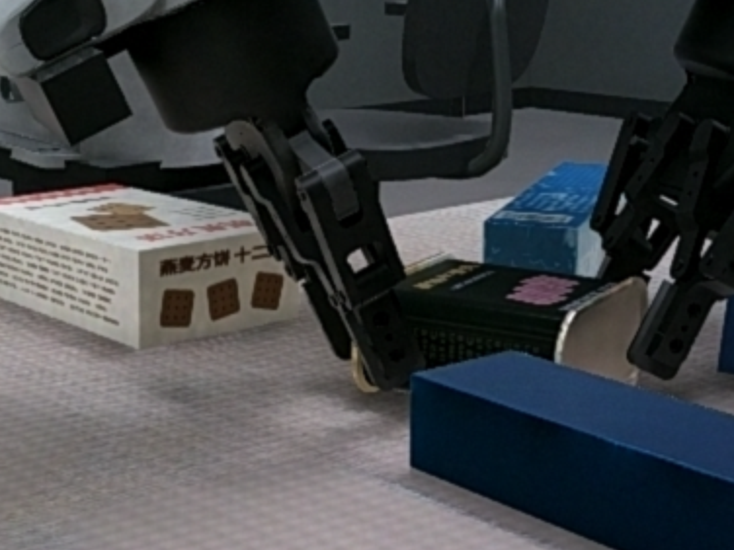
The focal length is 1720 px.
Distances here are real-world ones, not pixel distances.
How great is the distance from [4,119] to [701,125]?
0.68 meters

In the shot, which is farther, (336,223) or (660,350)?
(660,350)

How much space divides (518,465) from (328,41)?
178mm

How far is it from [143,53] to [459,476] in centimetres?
19.4

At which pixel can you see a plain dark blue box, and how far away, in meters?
(731, 521), 0.517 meters

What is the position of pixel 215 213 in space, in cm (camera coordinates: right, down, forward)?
(-7.5, -3.1, 85.4)

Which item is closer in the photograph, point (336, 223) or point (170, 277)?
point (336, 223)

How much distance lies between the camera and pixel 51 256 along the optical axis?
821 mm

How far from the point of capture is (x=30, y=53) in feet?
1.99

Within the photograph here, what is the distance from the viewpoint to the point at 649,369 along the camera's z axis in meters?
0.72

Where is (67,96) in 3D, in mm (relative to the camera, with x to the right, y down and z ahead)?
(-105, -63, 599)

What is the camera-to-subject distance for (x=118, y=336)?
0.79m

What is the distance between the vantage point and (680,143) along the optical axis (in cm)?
74.4

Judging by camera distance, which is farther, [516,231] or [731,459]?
[516,231]

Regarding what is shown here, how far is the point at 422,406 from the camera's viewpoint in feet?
2.02

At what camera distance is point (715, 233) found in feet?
2.34

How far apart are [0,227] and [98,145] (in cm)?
33.0

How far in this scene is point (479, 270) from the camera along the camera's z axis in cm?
74.5
